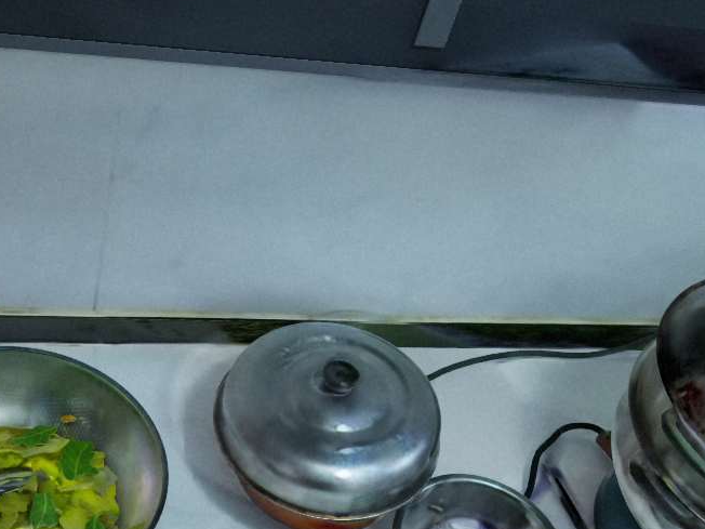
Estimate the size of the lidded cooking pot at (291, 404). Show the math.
Physical span ≈ 25.7 cm
Edges: (219, 385), (438, 458)
Span in the image = √((438 − 219)² + (458 − 385)²) = 231 px
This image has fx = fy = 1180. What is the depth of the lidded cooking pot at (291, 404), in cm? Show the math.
Distance from the camera = focal length × physical span ÷ span in the image = 1180 × 25.7 ÷ 231 = 131.3 cm
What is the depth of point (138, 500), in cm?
122.7
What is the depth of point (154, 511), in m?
1.18
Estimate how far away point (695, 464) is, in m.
1.17
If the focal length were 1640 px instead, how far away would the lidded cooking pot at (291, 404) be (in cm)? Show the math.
Distance from the camera = focal length × physical span ÷ span in the image = 1640 × 25.7 ÷ 231 = 182.5 cm
